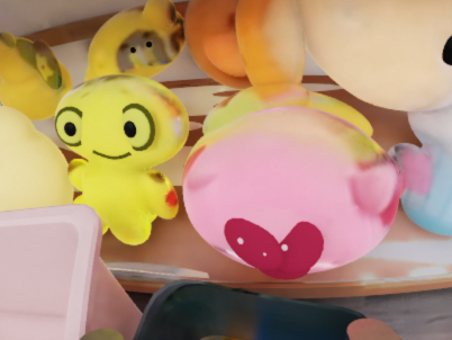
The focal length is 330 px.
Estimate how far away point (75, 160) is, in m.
0.331
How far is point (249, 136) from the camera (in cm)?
23.4
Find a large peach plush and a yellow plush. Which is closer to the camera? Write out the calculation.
Large peach plush: at (397, 47), depth ≈ 21.7 cm
Yellow plush: at (146, 115), depth ≈ 26.6 cm
Compare the depths: 21.7 < 26.6
Closer: large peach plush
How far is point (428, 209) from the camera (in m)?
0.267
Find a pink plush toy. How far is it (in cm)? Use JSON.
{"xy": [324, 167], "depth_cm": 20.7}
